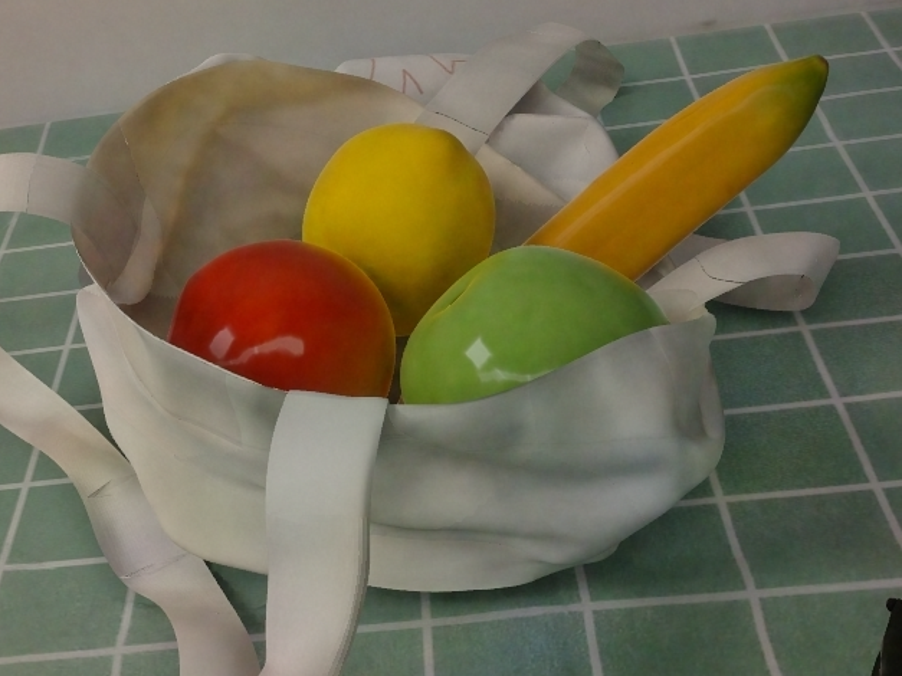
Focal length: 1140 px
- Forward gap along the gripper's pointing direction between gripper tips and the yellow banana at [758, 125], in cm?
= 26
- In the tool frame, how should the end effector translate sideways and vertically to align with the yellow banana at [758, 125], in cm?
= right 12, up 2
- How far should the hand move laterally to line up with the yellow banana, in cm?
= right 12
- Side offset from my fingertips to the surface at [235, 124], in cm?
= left 4
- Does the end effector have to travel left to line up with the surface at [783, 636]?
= no
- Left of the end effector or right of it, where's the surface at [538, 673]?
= right
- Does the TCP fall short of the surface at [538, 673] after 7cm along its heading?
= yes
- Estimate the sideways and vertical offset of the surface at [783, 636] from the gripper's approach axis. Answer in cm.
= right 12, down 11
